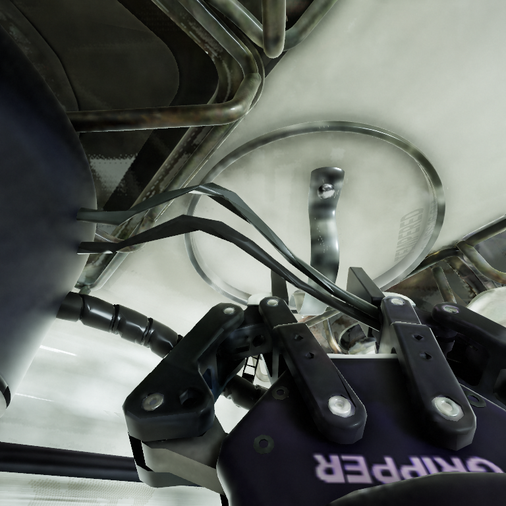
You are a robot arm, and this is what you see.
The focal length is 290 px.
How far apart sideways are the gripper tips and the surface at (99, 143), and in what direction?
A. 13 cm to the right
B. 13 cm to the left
B.
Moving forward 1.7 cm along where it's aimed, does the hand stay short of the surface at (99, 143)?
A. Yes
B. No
A.
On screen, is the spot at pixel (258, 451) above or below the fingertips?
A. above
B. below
B.
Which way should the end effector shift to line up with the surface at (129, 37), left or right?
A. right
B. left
B.
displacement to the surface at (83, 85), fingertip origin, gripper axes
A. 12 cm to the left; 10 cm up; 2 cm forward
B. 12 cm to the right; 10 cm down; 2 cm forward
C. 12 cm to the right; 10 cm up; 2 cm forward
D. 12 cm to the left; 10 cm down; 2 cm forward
A.
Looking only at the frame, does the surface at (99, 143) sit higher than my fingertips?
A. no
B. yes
B.
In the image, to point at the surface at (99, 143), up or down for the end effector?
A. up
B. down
A.
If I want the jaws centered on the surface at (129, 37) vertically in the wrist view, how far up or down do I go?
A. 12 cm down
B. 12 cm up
B.
